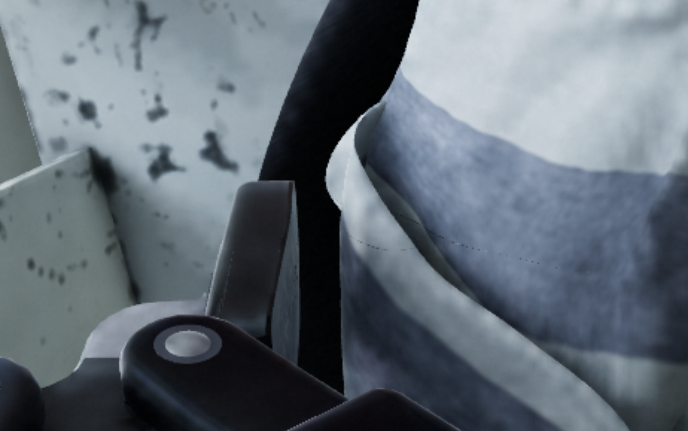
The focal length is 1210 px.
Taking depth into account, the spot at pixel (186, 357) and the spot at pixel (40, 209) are 201 mm apart.
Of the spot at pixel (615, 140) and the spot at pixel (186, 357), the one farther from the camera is the spot at pixel (615, 140).
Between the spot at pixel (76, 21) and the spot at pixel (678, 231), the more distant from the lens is the spot at pixel (76, 21).
